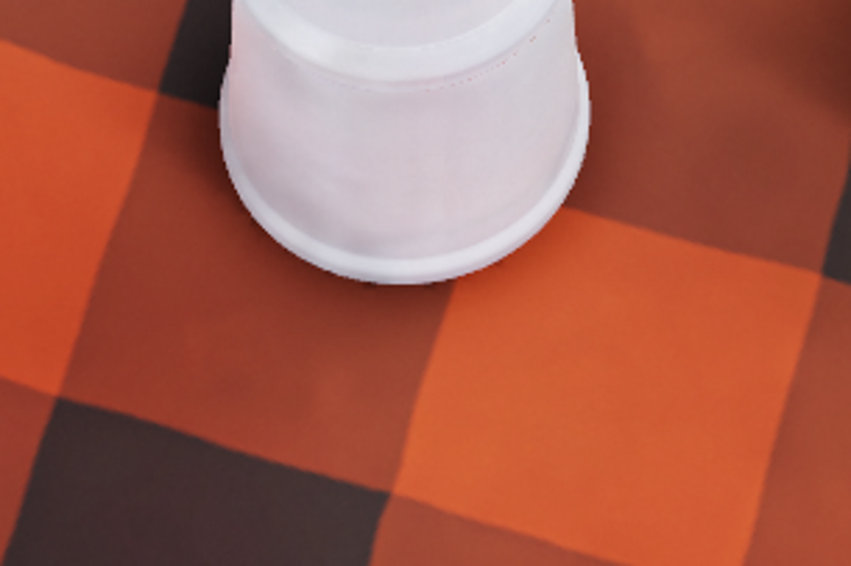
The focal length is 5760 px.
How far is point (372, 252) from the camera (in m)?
0.66
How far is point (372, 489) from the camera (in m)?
0.65
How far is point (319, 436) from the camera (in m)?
0.65
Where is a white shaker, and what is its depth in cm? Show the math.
Pixel: (411, 20)
Opposite edges: (234, 1), (571, 1)
Span in the image = 571 - 234 = 337 px
Actual span: about 3.8 cm
Distance from the camera = focal length * actual span / span in the image = 5760 * 3.8 / 337 = 64.9 cm
